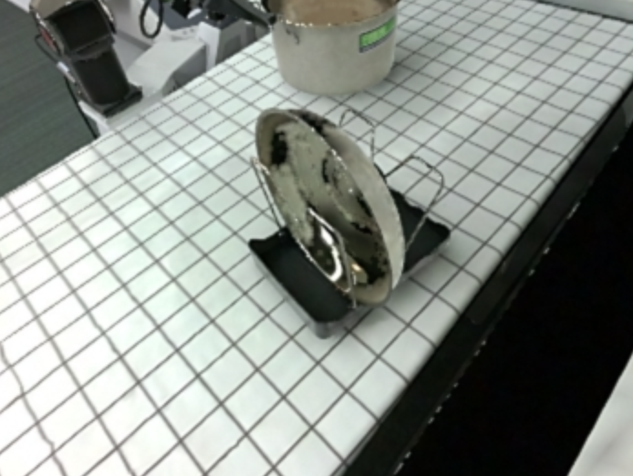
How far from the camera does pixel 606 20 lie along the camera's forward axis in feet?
2.596

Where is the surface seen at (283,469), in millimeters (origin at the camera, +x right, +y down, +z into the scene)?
(-30, 205, 394)

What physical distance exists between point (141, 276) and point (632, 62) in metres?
0.803

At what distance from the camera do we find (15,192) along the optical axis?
2.085ft

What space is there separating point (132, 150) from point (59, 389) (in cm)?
37.2

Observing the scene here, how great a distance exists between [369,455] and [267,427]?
0.770m

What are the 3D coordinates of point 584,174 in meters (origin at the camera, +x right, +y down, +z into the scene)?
(0.929, -0.224, 1.571)

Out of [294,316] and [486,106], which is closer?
[294,316]

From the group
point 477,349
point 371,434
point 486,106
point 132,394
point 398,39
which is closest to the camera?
point 371,434

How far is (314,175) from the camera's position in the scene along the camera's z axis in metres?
0.483

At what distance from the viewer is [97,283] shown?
0.527 meters

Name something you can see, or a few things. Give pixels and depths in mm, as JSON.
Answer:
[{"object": "black rack", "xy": [300, 279], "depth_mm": 508}, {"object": "cooking pot", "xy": [358, 30], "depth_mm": 628}]

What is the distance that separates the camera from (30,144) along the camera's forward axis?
75.35 inches

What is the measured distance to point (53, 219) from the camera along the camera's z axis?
59.6cm

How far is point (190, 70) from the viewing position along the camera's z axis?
3.099ft

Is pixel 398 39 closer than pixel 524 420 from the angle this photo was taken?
Yes

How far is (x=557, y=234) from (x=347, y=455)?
1.242 m

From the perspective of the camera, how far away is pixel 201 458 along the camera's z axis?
0.403 m
